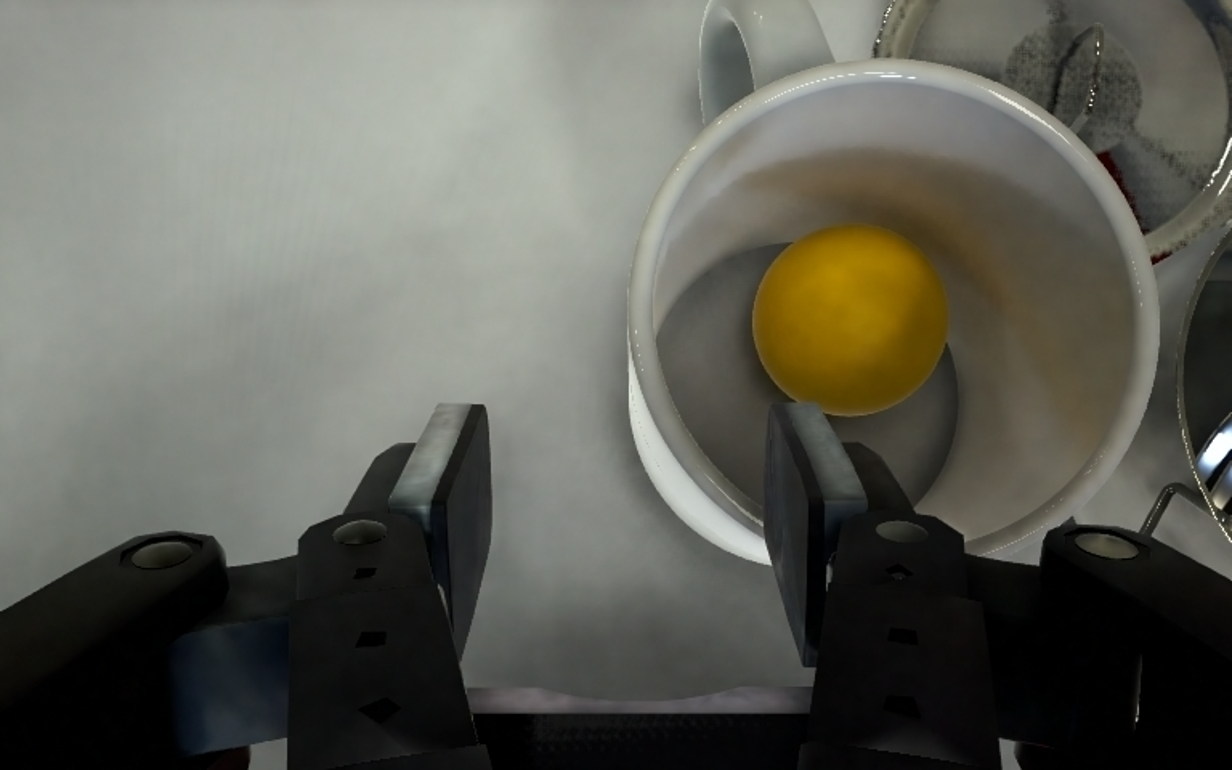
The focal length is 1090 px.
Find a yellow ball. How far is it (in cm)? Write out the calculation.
Location: (846, 312)
Edge pixels: (763, 276), (936, 362)
Size in pixels = √((936 − 763)² + (362 − 276)²) = 193 px
True size ≈ 4.0 cm
Depth = focal length × true size ÷ size in pixels = 1090 × 4.0 ÷ 193 = 22.6 cm
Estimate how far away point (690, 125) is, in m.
0.27
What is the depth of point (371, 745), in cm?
6.9
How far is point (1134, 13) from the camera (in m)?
0.28
